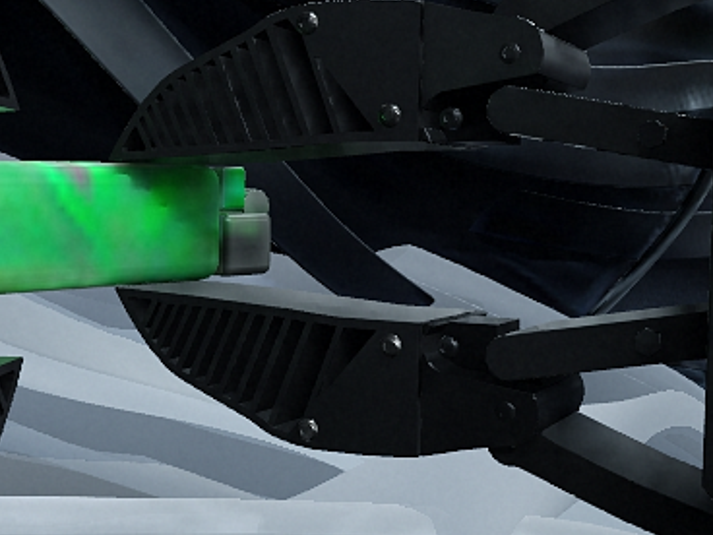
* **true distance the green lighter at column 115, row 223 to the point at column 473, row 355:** 7.0 centimeters.
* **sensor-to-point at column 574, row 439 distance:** 18.4 centimeters.
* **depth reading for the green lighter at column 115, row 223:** 21.0 centimeters.
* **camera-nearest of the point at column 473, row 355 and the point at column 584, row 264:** The point at column 473, row 355.
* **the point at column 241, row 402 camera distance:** 20.2 centimeters.
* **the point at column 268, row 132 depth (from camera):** 19.5 centimeters.
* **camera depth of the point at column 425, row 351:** 18.8 centimeters.
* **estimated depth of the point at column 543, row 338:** 17.6 centimeters.
